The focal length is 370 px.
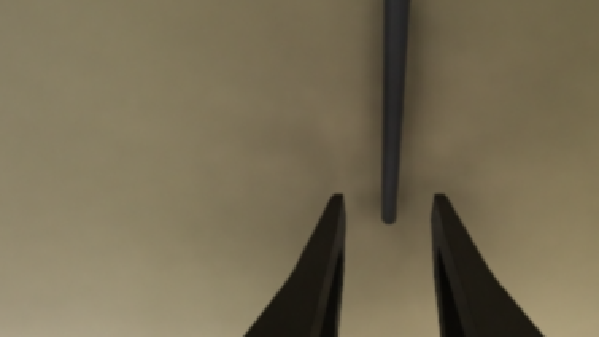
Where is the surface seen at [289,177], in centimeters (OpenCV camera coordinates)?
(-0.2, 0.2, 12.4)

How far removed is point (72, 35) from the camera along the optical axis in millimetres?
94

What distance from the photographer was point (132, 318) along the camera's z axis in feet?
0.828

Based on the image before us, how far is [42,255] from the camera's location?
0.192m

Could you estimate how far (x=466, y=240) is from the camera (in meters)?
0.086

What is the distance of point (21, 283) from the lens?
0.222 meters

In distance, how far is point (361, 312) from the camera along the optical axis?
213 millimetres

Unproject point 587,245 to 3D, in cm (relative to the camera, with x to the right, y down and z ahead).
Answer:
(11.6, 3.2, 13.2)

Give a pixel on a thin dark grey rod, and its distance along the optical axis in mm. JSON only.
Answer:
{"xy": [399, 3], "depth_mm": 65}

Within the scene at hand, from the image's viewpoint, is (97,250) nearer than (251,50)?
No

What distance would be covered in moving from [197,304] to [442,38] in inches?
7.77

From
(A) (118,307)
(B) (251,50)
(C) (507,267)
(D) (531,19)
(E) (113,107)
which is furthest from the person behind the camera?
(A) (118,307)

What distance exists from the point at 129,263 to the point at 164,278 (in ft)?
0.061

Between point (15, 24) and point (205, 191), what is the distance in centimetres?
6.6

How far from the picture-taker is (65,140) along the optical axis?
125 mm

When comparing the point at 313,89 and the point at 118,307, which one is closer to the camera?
the point at 313,89

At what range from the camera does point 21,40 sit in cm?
9.8

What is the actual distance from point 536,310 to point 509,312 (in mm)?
158
